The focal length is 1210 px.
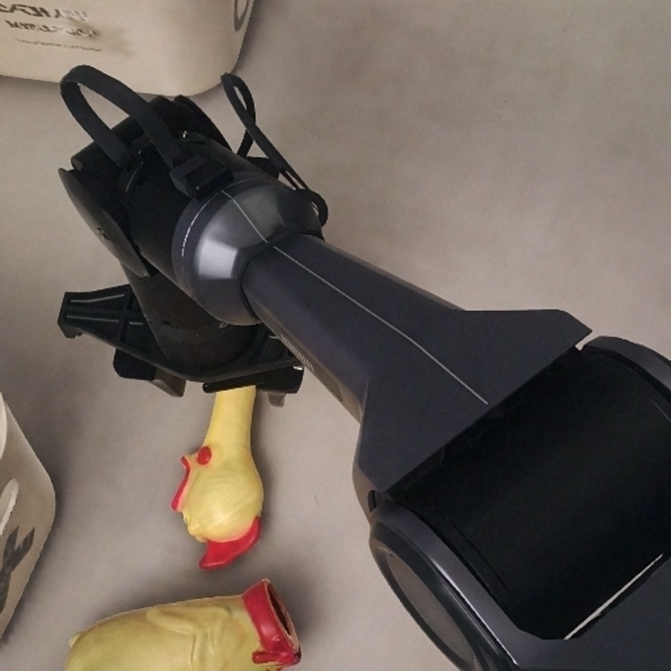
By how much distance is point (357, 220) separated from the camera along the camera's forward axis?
84.4cm

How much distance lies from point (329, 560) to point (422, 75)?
0.371 metres

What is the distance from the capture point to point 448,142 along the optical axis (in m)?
0.868

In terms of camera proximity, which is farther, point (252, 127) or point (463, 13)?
point (463, 13)

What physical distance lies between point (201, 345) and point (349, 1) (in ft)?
1.366

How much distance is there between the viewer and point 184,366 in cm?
64.2

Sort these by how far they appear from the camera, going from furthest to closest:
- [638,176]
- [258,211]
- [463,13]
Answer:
[463,13] → [638,176] → [258,211]

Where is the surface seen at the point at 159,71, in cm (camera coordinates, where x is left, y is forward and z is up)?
(12.5, 85.6, 18.8)

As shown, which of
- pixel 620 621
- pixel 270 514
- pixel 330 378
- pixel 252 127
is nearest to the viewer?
pixel 620 621

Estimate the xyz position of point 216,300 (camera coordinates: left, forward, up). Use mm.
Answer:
(44, 447, 13)

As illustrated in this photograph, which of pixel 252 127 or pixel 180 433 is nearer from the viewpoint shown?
pixel 252 127

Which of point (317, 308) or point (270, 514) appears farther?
point (270, 514)

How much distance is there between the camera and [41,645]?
2.391 ft

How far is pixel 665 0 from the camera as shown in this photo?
0.912 metres

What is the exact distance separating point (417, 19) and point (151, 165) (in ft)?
1.611

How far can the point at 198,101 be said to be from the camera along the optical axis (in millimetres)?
894

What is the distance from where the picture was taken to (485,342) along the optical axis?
0.360 meters

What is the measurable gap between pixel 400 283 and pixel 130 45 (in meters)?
0.503

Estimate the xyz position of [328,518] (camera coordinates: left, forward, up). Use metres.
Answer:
(0.004, 0.753, -0.114)

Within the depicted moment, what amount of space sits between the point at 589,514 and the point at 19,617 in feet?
1.653

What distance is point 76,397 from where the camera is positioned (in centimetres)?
79.7

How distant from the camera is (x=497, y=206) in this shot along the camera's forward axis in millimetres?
843

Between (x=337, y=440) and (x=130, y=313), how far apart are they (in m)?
0.181
